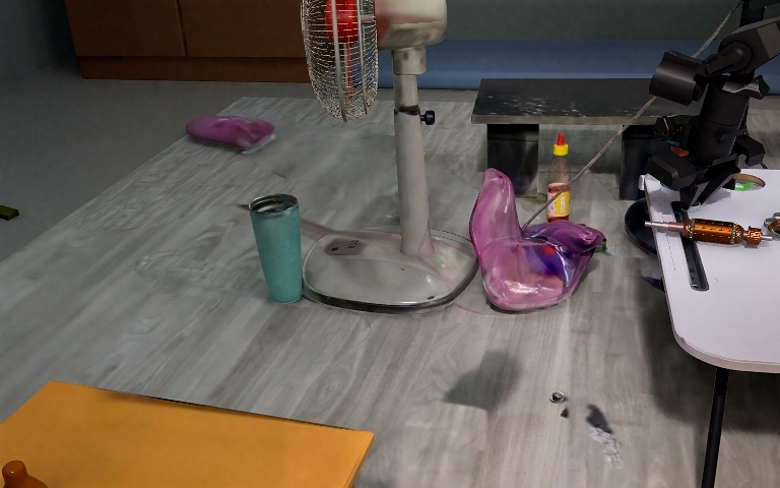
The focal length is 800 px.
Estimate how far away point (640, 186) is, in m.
1.82
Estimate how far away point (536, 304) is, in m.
1.45
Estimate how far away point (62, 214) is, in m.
2.00
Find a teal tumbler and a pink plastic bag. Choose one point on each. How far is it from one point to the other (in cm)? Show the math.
Teal tumbler: at (277, 228), depth: about 146.0 cm
Pink plastic bag: at (518, 278), depth: about 143.0 cm
Gap across the image: about 44.3 cm
Depth gap = 146.0 - 143.0 = 3.0 cm
Straight-line distance = sqrt(gap across the image^2 + depth gap^2) = sqrt(44.3^2 + 3.0^2) = 44.4 cm
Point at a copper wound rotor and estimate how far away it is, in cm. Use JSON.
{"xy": [728, 237], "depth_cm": 109.9}
